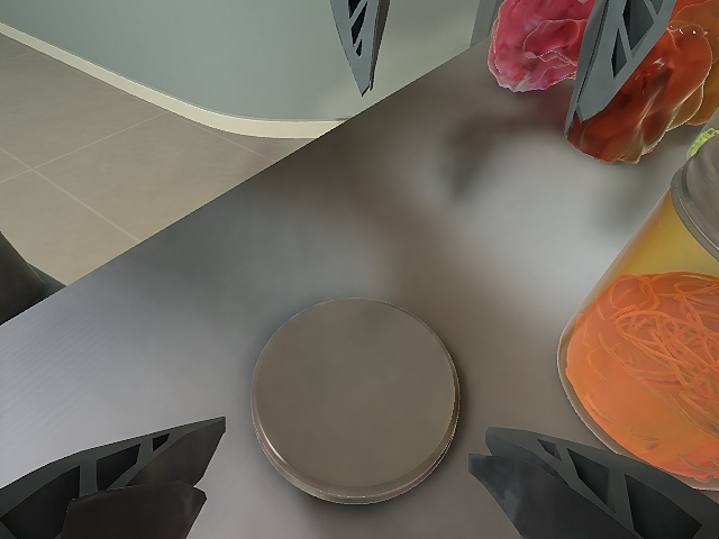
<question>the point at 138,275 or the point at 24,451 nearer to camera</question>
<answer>the point at 24,451</answer>
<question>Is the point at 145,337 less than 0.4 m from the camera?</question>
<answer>yes</answer>
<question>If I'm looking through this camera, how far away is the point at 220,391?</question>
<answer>0.164 m</answer>
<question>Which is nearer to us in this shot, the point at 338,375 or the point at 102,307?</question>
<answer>the point at 338,375</answer>
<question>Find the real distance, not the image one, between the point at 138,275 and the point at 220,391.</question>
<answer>0.086 m</answer>
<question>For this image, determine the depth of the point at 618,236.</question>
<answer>0.240 m</answer>
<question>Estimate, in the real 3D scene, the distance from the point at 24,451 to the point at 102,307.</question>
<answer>0.068 m</answer>
